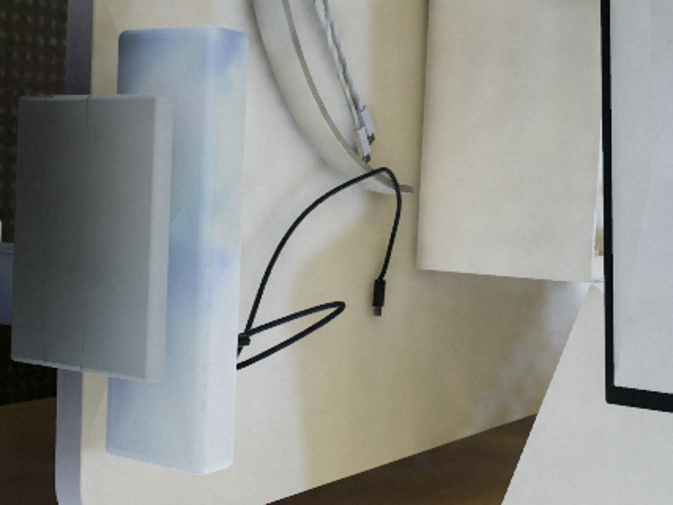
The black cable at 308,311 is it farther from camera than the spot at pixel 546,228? No
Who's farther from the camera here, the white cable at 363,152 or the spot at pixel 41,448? The spot at pixel 41,448
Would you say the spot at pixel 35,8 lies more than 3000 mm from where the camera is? No
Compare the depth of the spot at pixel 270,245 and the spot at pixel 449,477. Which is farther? The spot at pixel 449,477
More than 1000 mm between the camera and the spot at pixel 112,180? No
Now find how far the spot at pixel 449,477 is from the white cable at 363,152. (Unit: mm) Approx. 456 mm
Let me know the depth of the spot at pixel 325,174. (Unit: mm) Approx. 778 mm
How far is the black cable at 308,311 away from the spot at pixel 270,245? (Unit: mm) Approx. 104 mm
